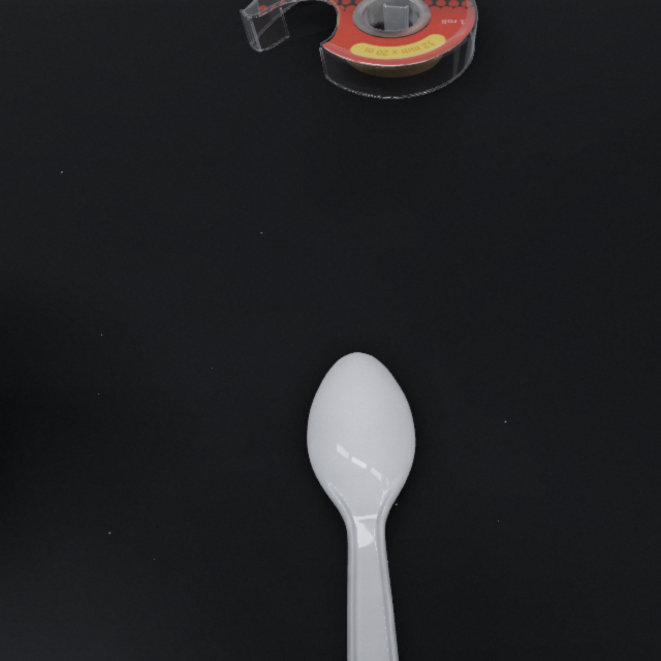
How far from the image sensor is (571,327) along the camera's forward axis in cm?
23.7

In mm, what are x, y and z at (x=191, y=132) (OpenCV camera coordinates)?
(-54, -77, 298)

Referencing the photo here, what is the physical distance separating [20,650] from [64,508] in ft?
0.123

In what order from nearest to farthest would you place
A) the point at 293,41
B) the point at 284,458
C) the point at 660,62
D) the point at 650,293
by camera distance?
the point at 284,458, the point at 650,293, the point at 660,62, the point at 293,41

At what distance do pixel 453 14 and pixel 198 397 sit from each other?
0.184 metres

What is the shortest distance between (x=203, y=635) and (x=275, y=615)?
0.061 ft

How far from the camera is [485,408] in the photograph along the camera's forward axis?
0.224 metres

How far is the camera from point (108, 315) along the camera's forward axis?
252mm

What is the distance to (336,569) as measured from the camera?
0.660 ft

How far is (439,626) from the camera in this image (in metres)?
0.192

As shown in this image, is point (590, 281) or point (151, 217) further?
point (151, 217)

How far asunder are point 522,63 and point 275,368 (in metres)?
0.168

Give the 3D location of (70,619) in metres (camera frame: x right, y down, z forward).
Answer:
(-0.067, 0.075, 0.199)

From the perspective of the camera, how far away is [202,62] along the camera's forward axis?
1.053ft

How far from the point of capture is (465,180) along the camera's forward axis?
0.901ft

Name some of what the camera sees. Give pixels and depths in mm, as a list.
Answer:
- white spoon (372, 418): 211 mm

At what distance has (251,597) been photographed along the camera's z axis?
199 mm
